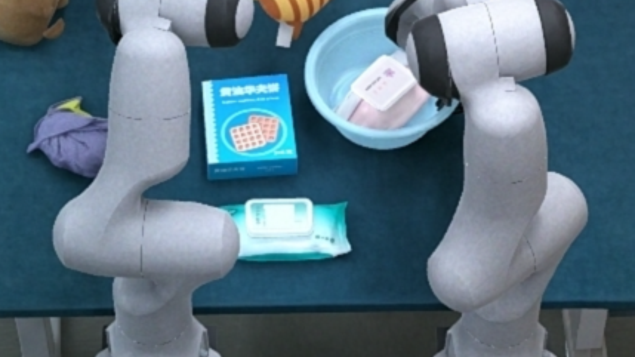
The depth of the blue waffle box located at (x=239, y=142) is 3.93 metres.
In this image, the depth of the wet wipes pack located at (x=274, y=222) is roughly 3.84 metres.
Measured point to point, the wet wipes pack located at (x=274, y=222) and the point at (x=191, y=139) are 0.24 metres apart.
The depth of the point at (x=336, y=174) is 3.95 metres.
